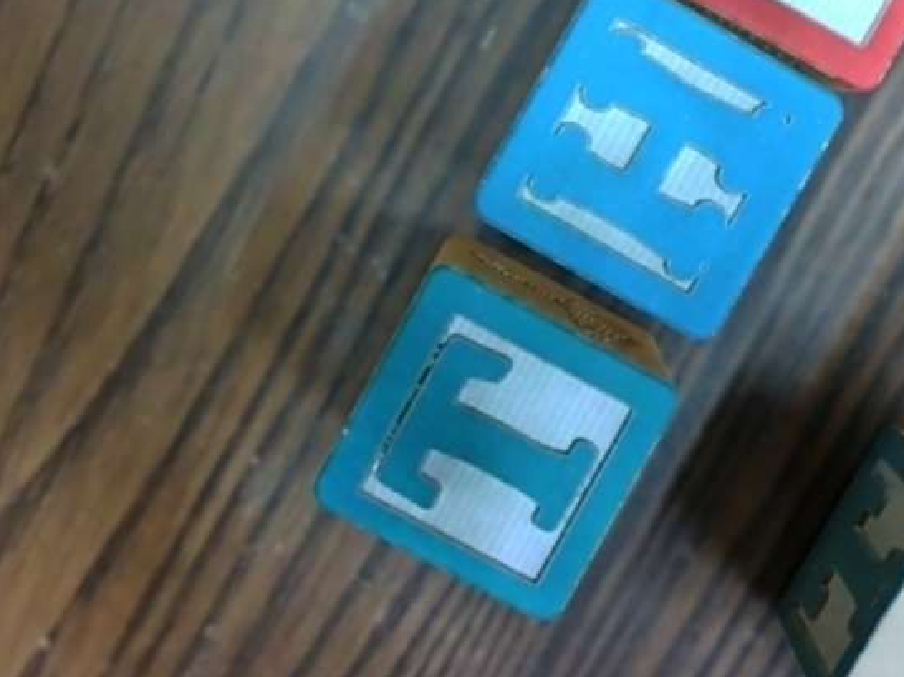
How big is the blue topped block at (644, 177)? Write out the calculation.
Physical size ≈ 3.0 cm
Opposite edges: (587, 278), (728, 31)
Apparent size = √((728 − 587)² + (278 − 31)²) = 284 px
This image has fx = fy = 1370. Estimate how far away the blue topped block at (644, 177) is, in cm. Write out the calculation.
Depth = focal length × physical size / apparent size = 1370 × 3.0 / 284 = 14.5 cm
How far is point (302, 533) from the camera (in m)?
0.179
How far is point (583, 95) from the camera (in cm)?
14.3
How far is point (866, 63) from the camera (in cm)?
14.4
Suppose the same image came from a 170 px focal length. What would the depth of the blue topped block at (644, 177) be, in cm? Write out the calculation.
Depth = focal length × physical size / apparent size = 170 × 3.0 / 284 = 1.8 cm
